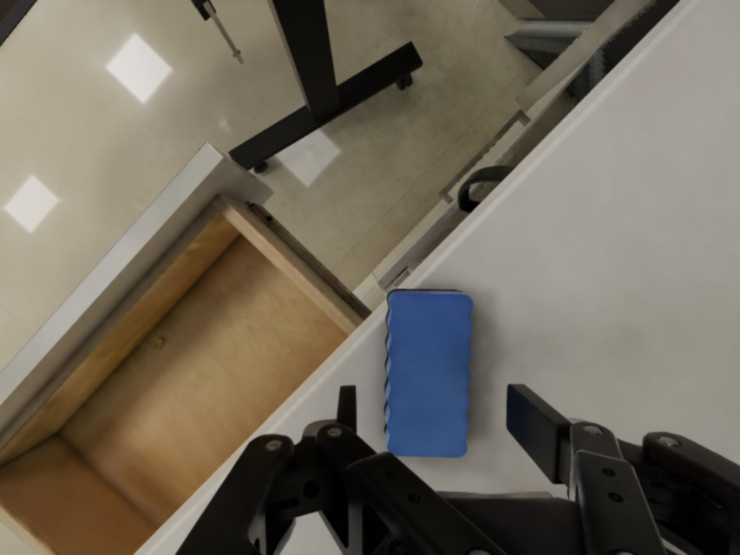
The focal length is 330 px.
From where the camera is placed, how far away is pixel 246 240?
388 mm

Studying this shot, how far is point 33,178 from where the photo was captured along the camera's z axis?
1.032 meters

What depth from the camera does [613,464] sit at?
86 mm

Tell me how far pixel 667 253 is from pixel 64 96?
59.98 inches

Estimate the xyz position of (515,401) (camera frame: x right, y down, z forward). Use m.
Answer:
(0.061, 0.053, 0.146)

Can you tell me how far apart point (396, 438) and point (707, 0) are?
1.108 ft

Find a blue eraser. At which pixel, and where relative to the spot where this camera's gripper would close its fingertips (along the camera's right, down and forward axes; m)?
(444, 381), offset (0.019, 0.008, 0.052)

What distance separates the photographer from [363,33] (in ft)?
3.382

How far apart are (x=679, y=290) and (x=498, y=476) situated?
17.6cm

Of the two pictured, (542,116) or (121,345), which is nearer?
(121,345)

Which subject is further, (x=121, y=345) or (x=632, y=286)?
(x=121, y=345)

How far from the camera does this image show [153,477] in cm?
40.7

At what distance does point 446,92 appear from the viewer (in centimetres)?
105.3

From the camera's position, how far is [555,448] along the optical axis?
11.8 cm

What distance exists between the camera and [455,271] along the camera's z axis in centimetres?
23.0

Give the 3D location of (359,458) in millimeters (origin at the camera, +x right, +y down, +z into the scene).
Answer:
(-3, 50, 92)

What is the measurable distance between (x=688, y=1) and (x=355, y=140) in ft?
2.957

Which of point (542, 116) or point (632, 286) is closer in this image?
point (632, 286)
